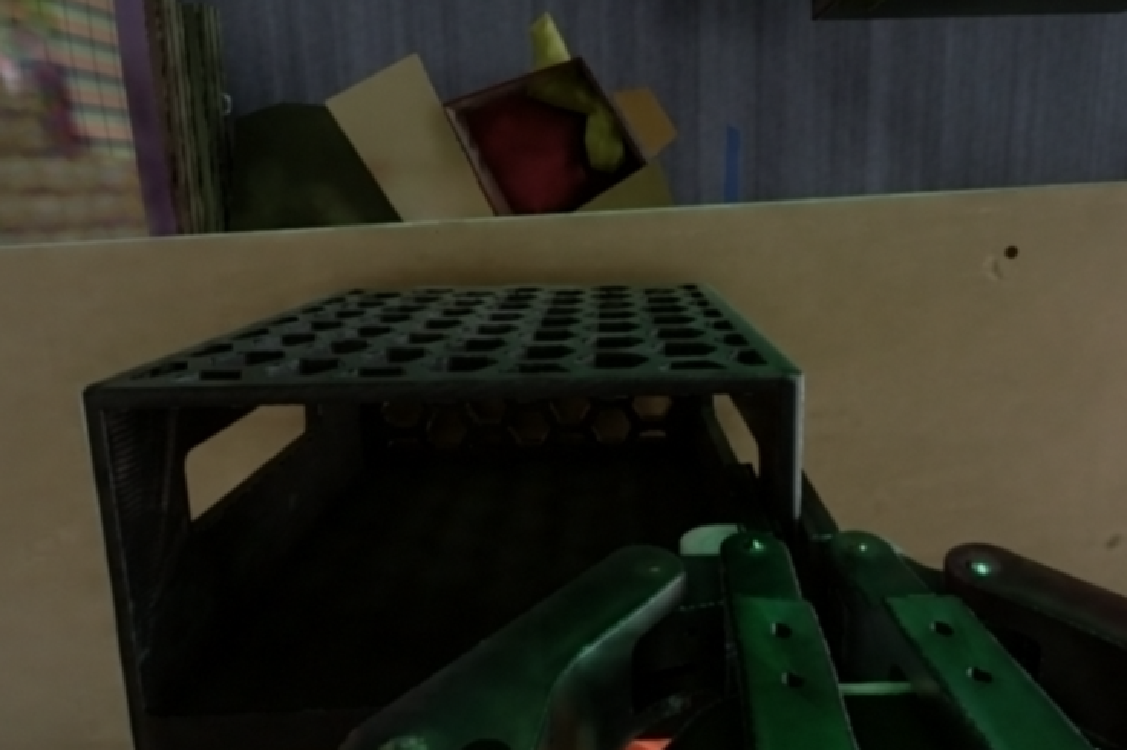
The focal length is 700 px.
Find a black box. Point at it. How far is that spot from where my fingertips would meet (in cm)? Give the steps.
Where the fingertips would meet: pixel (761, 503), depth ≈ 16.8 cm
Black box: pixel (268, 617), depth ≈ 17.1 cm
Forward = object depth − fingertip depth = 17.1 − 16.8 = 0.3 cm
Right of the fingertips ≈ -11.9 cm
Down from the fingertips ≈ 2.9 cm
Distance = √(forward² + right² + down²) = √(0.3² + (-11.9)² + 2.9²) = 12.3 cm
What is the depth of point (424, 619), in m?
0.169
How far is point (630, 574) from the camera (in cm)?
11.4
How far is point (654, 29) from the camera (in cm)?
107.2
